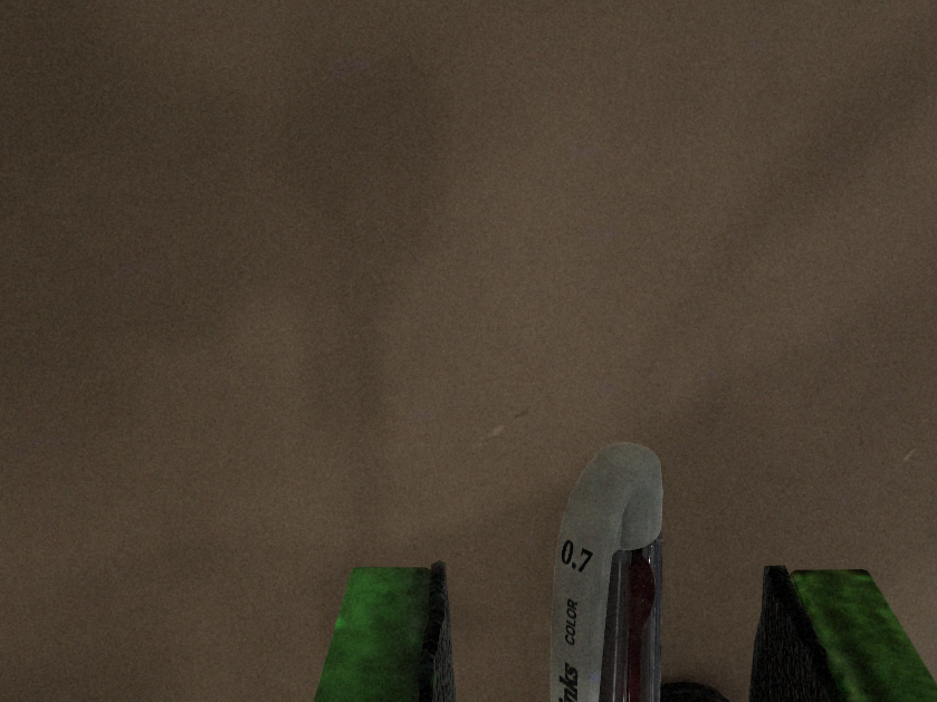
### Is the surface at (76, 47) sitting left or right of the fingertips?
Left

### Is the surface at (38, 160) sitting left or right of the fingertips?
Left

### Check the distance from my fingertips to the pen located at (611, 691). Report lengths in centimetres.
1.4 centimetres

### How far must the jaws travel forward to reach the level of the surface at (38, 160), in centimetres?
7.4 centimetres

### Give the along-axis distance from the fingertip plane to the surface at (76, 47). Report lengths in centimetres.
7.4 centimetres

